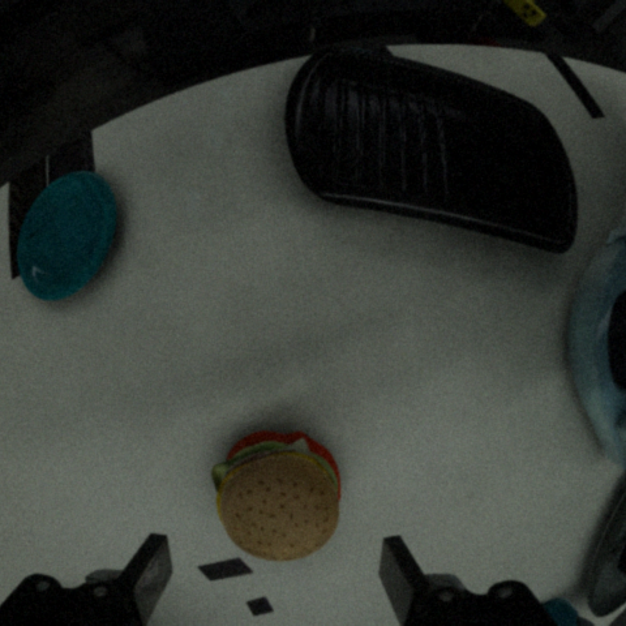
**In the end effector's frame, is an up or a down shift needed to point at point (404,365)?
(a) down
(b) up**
b

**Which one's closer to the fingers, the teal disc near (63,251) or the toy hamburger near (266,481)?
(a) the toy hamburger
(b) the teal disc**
a

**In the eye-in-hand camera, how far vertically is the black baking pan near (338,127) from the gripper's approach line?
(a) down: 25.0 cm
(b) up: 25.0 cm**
b

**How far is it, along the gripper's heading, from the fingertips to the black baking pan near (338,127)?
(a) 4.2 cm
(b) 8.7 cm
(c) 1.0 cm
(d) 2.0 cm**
b

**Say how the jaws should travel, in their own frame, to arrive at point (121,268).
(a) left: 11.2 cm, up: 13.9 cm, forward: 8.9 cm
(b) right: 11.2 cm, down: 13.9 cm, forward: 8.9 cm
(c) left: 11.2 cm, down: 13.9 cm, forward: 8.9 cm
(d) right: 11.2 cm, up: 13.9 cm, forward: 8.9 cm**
a

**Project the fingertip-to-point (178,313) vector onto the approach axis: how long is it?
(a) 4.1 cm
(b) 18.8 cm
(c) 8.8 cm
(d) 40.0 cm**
c

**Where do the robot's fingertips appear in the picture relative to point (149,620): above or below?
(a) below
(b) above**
b

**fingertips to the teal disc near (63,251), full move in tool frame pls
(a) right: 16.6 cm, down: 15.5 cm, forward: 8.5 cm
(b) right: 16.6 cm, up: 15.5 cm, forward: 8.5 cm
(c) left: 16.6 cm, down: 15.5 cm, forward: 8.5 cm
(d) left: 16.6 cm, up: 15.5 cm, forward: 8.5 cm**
d

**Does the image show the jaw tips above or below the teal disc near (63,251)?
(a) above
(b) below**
b

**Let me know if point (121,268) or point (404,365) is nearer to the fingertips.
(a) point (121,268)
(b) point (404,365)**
b

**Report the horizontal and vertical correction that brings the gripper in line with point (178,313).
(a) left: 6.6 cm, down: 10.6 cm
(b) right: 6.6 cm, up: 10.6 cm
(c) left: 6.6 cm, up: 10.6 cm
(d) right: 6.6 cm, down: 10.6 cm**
c

